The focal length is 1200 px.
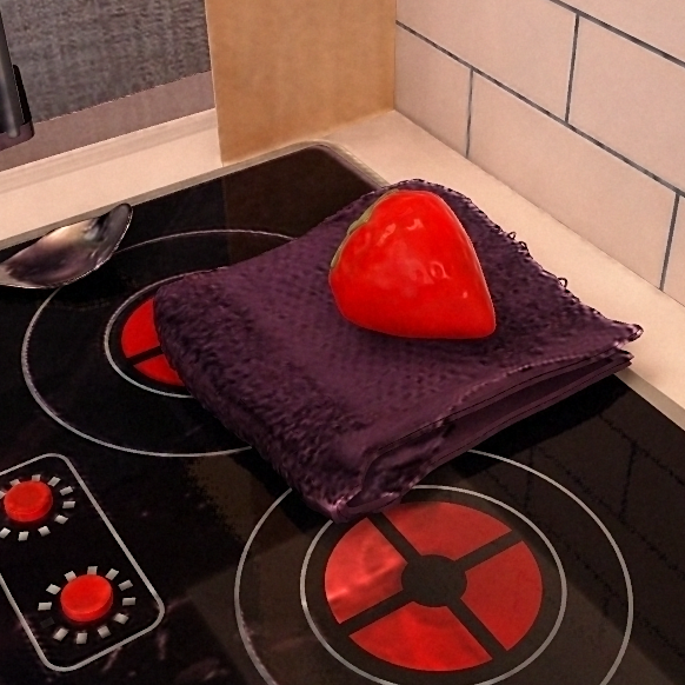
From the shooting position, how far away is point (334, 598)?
0.276 m

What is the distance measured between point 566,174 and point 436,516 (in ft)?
0.483

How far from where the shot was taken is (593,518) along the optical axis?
0.964 ft

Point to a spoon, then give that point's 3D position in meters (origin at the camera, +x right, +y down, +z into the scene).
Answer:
[59,252], at (-0.091, -0.029, 0.385)

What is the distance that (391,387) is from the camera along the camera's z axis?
31.4cm

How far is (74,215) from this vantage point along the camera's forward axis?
0.407 m

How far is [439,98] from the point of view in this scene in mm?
441

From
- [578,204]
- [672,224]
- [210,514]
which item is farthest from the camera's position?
[578,204]

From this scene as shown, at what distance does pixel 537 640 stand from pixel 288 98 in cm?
23.8

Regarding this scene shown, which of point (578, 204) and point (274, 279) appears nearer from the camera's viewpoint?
point (274, 279)

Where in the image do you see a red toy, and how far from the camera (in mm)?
[407,232], 307 mm

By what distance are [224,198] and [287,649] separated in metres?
0.192

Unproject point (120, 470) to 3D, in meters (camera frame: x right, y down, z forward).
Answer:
(-0.058, 0.033, 0.310)

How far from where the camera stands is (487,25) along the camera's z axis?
401mm

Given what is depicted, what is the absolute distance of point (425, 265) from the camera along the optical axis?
0.308m

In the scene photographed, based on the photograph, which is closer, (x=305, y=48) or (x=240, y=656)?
(x=240, y=656)

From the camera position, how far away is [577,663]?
26.1 centimetres

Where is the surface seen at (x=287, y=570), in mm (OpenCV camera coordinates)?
(-13, 54, 283)

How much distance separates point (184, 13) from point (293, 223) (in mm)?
182
